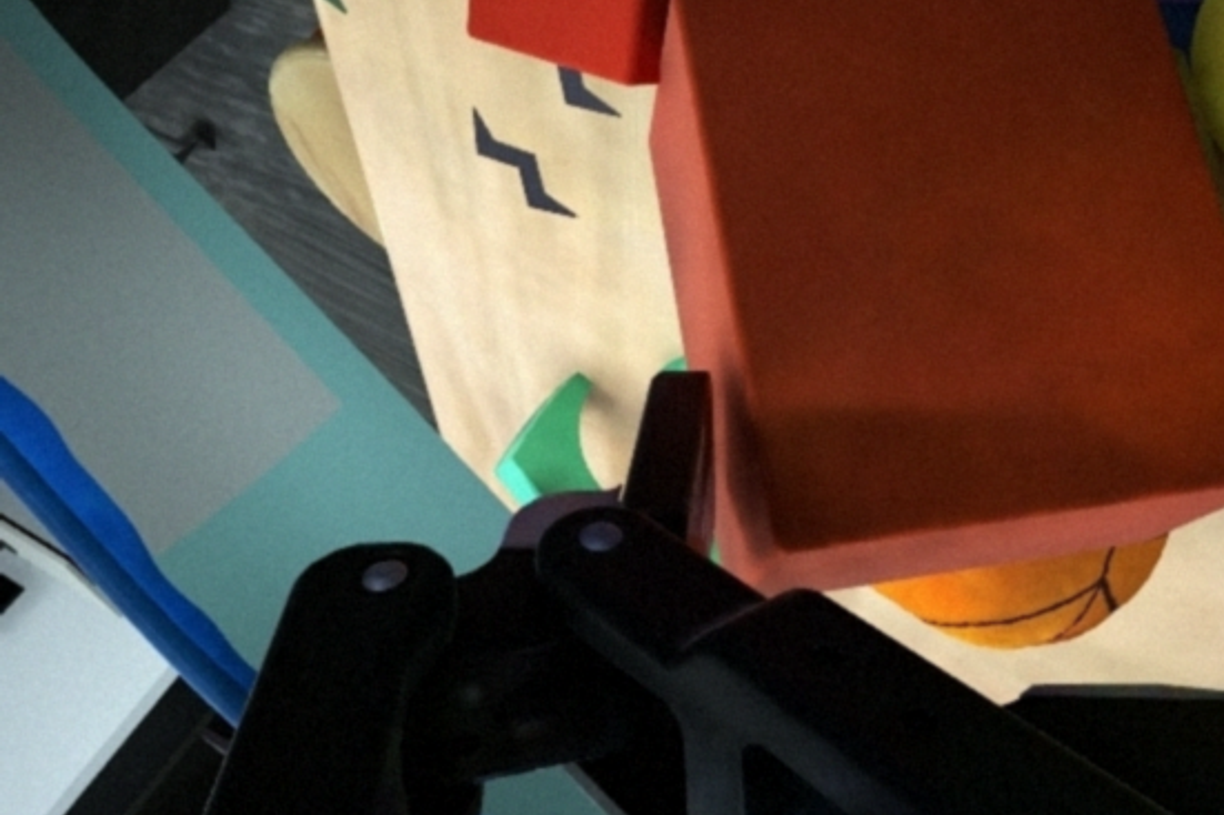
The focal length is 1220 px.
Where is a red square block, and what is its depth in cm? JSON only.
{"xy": [938, 285], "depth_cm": 14.6}
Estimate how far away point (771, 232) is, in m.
0.15
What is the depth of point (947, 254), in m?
0.15
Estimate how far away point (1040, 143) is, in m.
0.15
